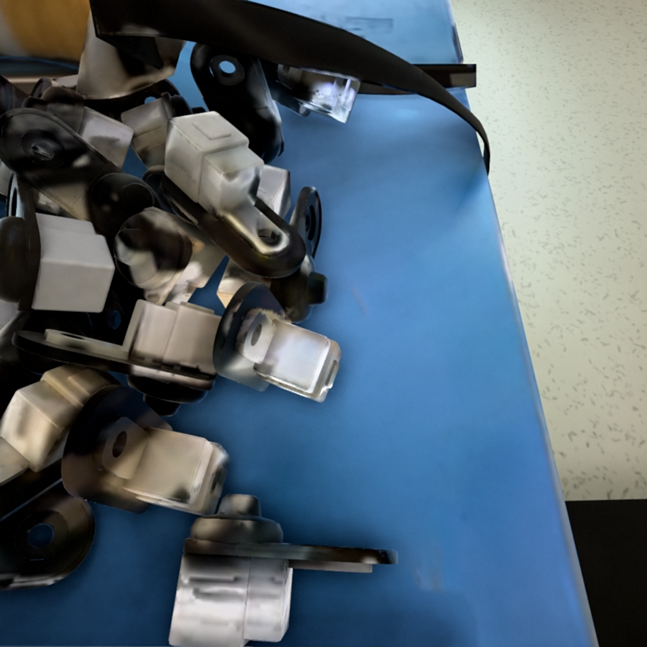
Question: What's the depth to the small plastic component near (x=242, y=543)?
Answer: 10.8 cm

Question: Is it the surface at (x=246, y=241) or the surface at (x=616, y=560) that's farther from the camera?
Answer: The surface at (x=616, y=560)

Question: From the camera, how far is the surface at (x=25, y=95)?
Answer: 19.6 cm

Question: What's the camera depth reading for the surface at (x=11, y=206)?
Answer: 15.1 cm

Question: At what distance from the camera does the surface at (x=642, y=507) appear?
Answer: 70.3 cm

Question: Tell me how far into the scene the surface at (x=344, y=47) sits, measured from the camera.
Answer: 17.0 cm

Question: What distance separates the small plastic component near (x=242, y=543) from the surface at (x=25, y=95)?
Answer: 20.2 cm

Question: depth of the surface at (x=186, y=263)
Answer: 14.2 cm

